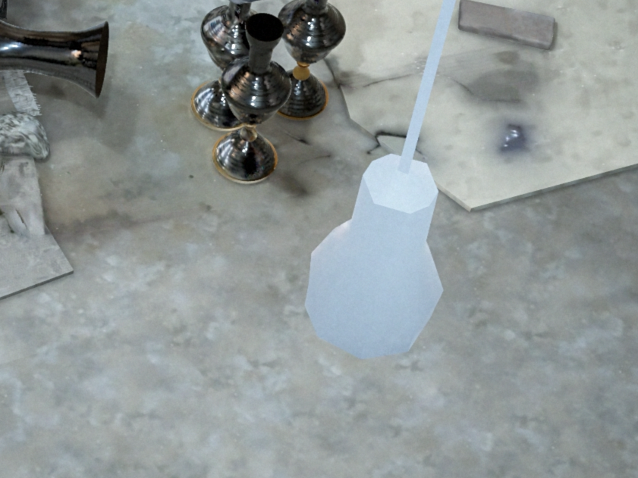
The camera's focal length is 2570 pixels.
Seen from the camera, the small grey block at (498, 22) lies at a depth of 4.38 m.
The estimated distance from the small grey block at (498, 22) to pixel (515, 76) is 0.11 m.
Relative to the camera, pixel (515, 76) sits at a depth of 4.33 m.
